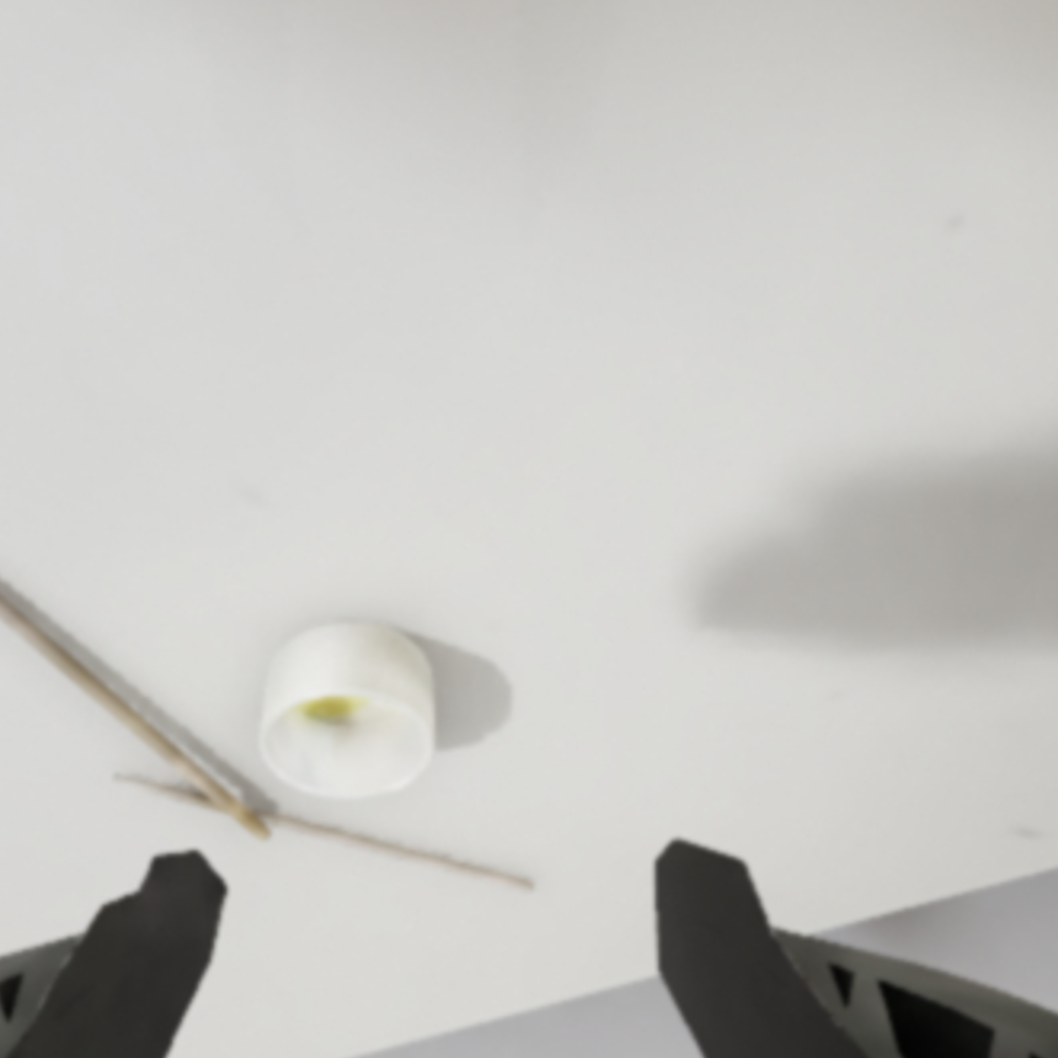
true width of the white bottle cap: 1.2 inches
